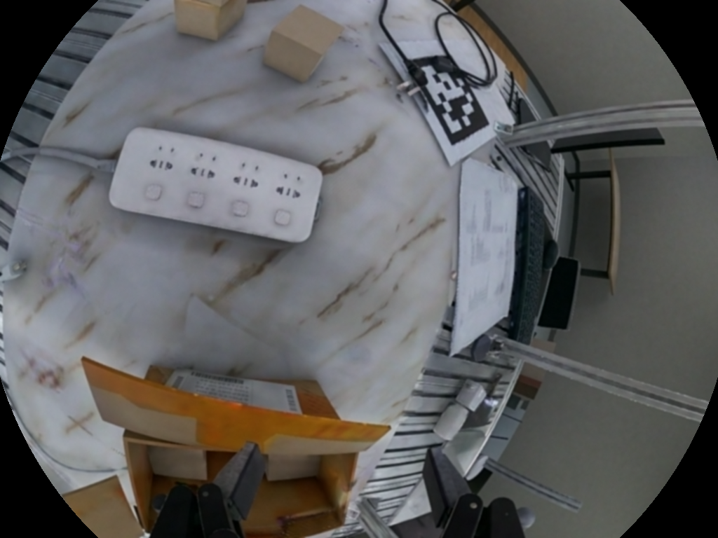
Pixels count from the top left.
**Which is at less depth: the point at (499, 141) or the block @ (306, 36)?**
In the comparison between the point at (499, 141) and the block @ (306, 36), the closer to the camera is the block @ (306, 36).

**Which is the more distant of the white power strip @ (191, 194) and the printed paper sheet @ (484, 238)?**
Between the white power strip @ (191, 194) and the printed paper sheet @ (484, 238), the one lying at greater depth is the printed paper sheet.

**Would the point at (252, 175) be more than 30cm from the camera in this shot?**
No.

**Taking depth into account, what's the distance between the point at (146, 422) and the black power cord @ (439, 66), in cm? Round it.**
The estimated distance from the black power cord @ (439, 66) to the point at (146, 422) is 54cm.

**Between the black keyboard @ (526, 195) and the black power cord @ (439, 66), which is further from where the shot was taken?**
Of the pair the black power cord @ (439, 66) and the black keyboard @ (526, 195), the one farther out is the black keyboard.

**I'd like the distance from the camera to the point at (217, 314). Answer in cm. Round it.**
Looking through the camera, the point at (217, 314) is about 23cm away.

